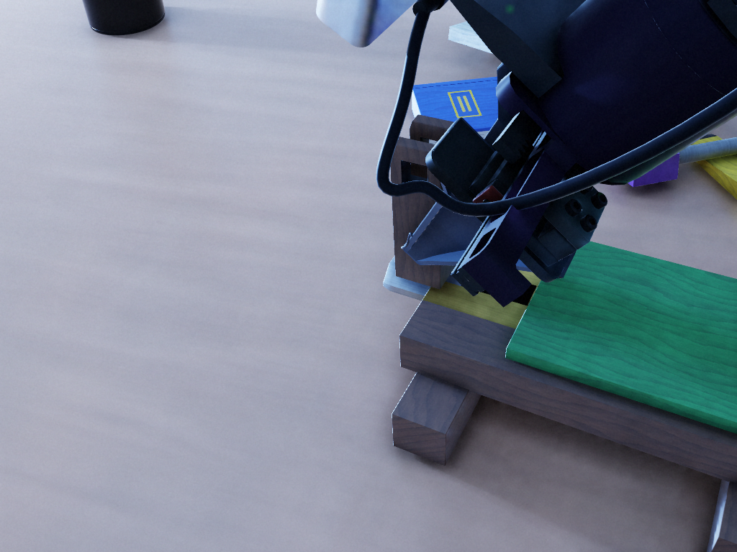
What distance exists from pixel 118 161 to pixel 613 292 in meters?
0.336

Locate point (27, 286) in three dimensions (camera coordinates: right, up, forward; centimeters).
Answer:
(-18.6, -0.6, 42.1)

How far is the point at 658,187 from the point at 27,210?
1.251 ft

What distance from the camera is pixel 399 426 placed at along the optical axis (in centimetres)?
31.7

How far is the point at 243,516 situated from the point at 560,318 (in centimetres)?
15.1

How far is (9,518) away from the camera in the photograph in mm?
314

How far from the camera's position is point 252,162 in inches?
19.70

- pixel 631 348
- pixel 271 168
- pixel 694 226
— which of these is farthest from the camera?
pixel 271 168

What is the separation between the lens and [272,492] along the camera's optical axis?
0.316 m

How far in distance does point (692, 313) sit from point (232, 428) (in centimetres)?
20.0

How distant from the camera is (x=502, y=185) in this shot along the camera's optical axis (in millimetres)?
246

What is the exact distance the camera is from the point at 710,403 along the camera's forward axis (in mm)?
279

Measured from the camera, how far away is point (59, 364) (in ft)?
1.235

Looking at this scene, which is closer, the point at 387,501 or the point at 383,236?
the point at 387,501

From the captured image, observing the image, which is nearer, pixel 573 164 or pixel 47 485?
pixel 573 164

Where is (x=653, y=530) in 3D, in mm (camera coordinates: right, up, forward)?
(109, -98, 295)

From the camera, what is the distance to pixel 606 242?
1.385ft

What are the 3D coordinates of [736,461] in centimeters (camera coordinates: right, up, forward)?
(13.1, -6.6, 27.5)

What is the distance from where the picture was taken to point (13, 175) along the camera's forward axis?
0.504 m

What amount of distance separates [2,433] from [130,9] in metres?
0.418

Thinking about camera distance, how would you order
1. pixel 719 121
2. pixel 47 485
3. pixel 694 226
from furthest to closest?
1. pixel 694 226
2. pixel 47 485
3. pixel 719 121

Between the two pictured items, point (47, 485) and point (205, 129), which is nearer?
point (47, 485)

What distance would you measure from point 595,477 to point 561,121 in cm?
15.3
